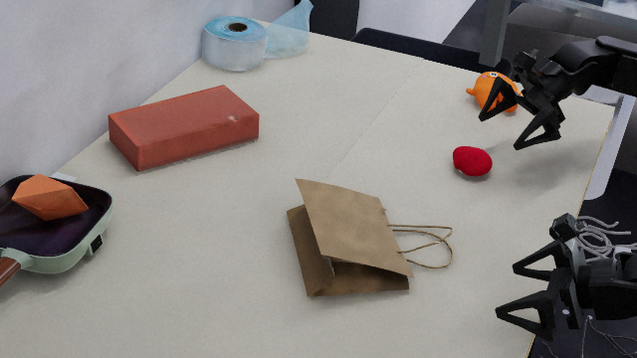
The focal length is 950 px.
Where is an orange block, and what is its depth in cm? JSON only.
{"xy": [43, 194], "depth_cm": 138.4}
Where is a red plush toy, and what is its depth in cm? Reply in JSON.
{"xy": [479, 166], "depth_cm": 160.6}
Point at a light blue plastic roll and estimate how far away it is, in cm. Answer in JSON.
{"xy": [224, 41], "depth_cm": 188.6}
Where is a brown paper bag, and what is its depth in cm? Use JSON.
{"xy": [336, 220], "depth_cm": 140.2}
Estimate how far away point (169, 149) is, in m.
1.594
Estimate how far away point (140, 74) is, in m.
1.746
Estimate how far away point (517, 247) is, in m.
1.468
